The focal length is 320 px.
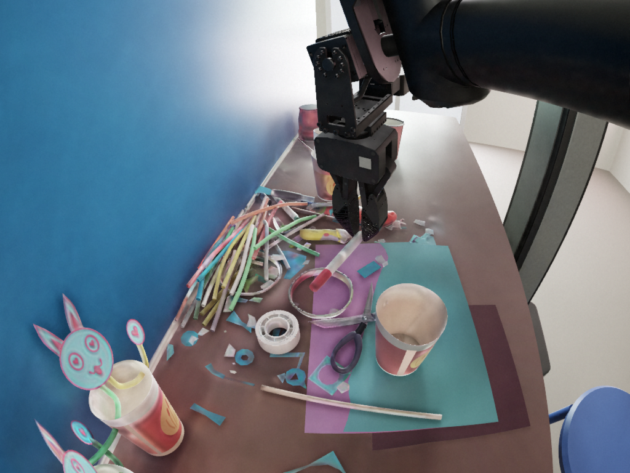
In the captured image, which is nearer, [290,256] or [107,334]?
[107,334]

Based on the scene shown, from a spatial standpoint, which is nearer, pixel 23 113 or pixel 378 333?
pixel 23 113

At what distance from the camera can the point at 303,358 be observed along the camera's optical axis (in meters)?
0.352

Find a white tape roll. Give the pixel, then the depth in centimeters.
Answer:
(277, 347), 34.6 centimeters

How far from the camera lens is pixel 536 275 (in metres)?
0.590

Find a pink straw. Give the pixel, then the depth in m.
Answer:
(209,258), 0.441 m

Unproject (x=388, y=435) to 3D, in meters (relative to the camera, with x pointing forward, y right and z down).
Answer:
(0.272, 0.074, 0.200)

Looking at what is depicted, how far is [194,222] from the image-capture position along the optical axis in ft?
1.402

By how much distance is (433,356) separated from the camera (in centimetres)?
33.9

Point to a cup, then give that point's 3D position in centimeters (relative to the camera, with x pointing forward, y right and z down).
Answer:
(133, 384), at (24.9, -17.4, 14.1)

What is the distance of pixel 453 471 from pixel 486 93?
0.346 metres

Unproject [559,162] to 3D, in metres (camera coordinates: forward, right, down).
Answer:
(0.435, 0.430, -0.129)

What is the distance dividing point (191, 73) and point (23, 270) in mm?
310

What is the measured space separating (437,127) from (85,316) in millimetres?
1010

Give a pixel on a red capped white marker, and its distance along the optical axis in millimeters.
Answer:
[341,255], 415 millimeters

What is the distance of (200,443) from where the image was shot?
269 millimetres

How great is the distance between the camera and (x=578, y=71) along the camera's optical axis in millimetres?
99

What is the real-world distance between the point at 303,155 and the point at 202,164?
1.259 ft

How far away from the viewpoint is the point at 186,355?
1.164 feet

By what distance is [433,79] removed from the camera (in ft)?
0.698

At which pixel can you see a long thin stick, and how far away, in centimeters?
(390, 411), 28.7 centimeters

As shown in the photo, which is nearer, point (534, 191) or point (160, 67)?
point (160, 67)
